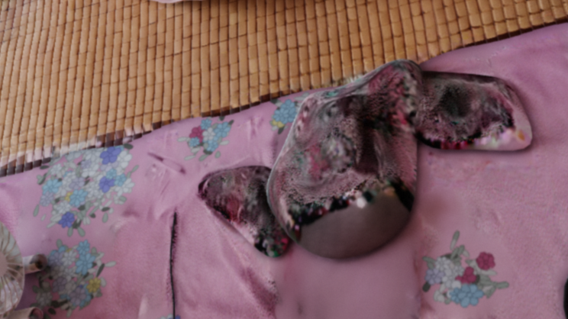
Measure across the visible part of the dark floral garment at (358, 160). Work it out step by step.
Physical size ≈ 52.2 cm
Edges: (245, 237), (485, 75)
Size in the image = √((485 - 245)² + (237 - 75)²) = 290 px
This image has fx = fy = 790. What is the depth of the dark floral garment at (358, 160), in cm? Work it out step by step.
Distance = focal length · physical size / size in the image = 790 · 52.2 / 290 = 142.2 cm
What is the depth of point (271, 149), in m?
1.506
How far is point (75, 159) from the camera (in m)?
1.652
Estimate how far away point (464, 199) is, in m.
1.339
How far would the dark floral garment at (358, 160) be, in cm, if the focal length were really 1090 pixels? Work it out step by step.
Distance = focal length · physical size / size in the image = 1090 · 52.2 / 290 = 196.2 cm
